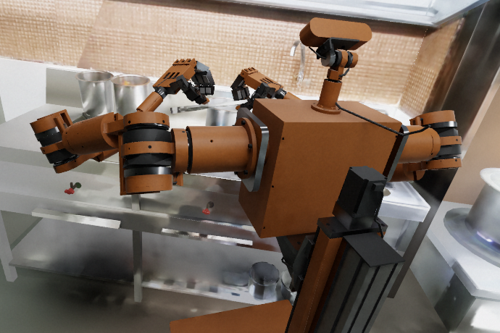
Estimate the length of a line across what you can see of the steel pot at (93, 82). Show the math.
Actual size ≈ 17.0 cm
Opposite edges: (80, 93), (112, 93)
Size in the image = 112 - 80 = 32 px
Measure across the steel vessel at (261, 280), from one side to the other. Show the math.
Actual size ≈ 15.5 cm
Opposite edges: (249, 276), (276, 285)
Size in the image = sqrt((276 - 249)^2 + (285 - 276)^2) = 28 px
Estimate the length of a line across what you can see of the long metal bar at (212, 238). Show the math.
Actual size ≈ 43.8 cm
Opposite edges: (161, 231), (252, 244)
Size in the image = sqrt((252 - 161)^2 + (244 - 231)^2) = 92 px
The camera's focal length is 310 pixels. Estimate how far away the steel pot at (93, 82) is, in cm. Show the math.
Distance = focal length * actual size / size in the image = 310 * 17.0 / 32 = 164.7 cm
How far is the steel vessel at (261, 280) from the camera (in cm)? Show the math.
Distance = focal length * actual size / size in the image = 310 * 15.5 / 28 = 171.6 cm
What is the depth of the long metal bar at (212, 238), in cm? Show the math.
Distance = focal length * actual size / size in the image = 310 * 43.8 / 92 = 147.6 cm
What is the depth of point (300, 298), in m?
0.716
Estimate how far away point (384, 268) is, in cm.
56.0
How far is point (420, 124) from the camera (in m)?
0.860
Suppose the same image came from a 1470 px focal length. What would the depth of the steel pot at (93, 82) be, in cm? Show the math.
Distance = focal length * actual size / size in the image = 1470 * 17.0 / 32 = 780.9 cm
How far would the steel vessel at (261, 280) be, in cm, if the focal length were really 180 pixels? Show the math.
Distance = focal length * actual size / size in the image = 180 * 15.5 / 28 = 99.6 cm
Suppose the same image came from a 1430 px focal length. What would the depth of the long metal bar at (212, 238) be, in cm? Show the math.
Distance = focal length * actual size / size in the image = 1430 * 43.8 / 92 = 680.8 cm
